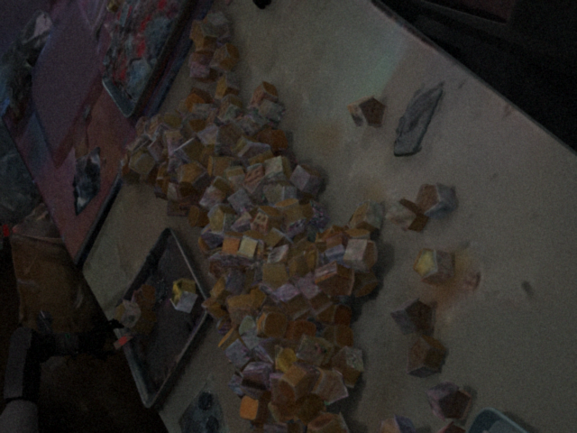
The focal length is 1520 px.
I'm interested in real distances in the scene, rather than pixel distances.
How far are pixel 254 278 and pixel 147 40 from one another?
4.151 ft

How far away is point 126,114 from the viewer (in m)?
4.423

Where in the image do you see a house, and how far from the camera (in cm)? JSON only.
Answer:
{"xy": [130, 311], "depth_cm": 398.4}

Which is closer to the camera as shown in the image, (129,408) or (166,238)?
(166,238)

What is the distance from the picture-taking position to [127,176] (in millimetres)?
4332

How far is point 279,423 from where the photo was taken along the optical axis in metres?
3.237

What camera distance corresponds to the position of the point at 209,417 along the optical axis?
3638 mm

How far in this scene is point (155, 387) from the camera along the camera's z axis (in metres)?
3.925

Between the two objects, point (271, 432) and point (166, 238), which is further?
point (166, 238)

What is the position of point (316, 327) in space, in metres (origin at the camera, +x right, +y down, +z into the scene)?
(0.061, 0.238, 3.278)

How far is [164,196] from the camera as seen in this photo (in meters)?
4.065

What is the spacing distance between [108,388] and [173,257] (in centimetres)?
65.9

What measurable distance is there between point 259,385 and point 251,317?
0.539ft

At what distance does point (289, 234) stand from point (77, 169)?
4.472 ft

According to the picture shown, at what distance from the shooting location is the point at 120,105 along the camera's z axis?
447.2 centimetres

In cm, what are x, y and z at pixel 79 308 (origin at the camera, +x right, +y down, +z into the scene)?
(-60.9, 26.7, 444.6)

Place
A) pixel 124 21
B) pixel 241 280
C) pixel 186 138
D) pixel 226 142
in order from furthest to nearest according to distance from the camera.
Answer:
pixel 124 21
pixel 186 138
pixel 226 142
pixel 241 280

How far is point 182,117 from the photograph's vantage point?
4.100 m
